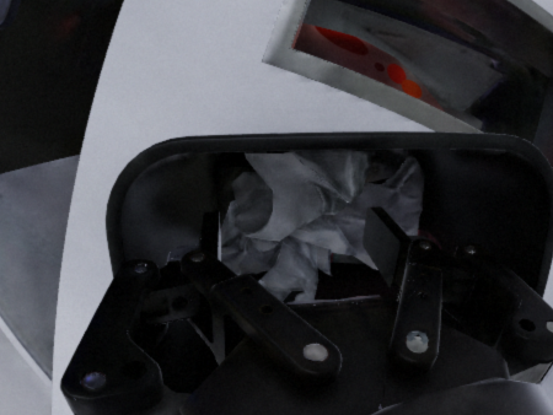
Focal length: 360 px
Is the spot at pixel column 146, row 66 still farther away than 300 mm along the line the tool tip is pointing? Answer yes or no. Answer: no
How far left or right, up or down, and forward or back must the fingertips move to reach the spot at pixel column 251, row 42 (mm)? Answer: left: 11, up: 86, forward: 137
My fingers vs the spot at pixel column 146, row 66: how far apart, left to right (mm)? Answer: left: 96
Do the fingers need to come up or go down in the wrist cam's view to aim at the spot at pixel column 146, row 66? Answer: up
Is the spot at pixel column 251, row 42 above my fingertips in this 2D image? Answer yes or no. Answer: yes
